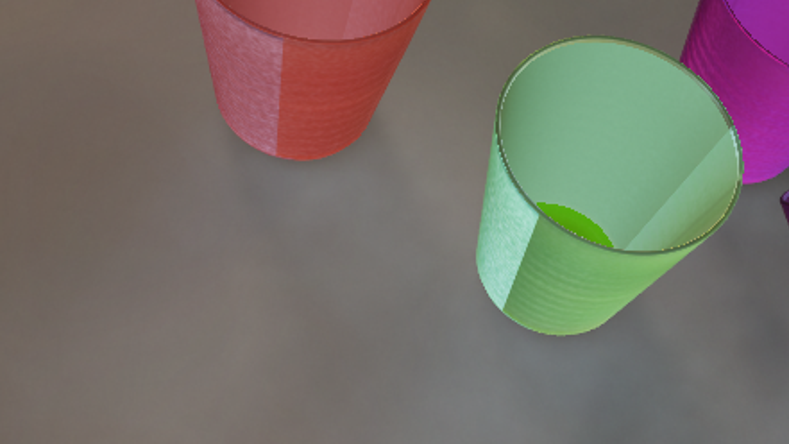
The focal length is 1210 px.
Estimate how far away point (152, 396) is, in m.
0.367
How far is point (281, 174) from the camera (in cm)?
41.3
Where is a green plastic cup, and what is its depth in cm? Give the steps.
Location: (580, 136)
Endpoints: (593, 328), (634, 41)
Span in the image = √((634 − 593)² + (328 − 41)²) = 290 px
Actual span ≈ 9.2 cm
Depth = focal length × actual span / span in the image = 1210 × 9.2 / 290 = 38.4 cm
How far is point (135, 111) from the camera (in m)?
0.409
